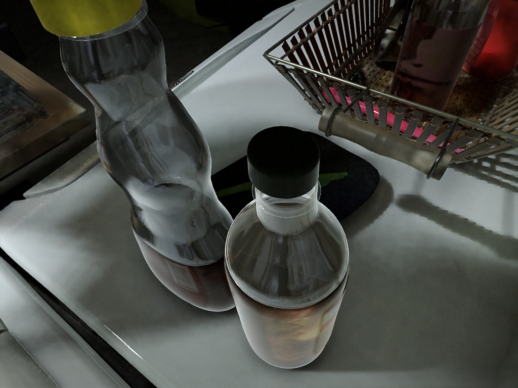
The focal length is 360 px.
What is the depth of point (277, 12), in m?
0.733
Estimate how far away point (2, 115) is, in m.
0.584
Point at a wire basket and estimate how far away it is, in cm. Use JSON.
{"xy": [385, 143], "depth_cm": 25.2}
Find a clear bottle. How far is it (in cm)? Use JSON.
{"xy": [287, 304], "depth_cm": 17.5}
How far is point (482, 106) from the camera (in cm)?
43.4
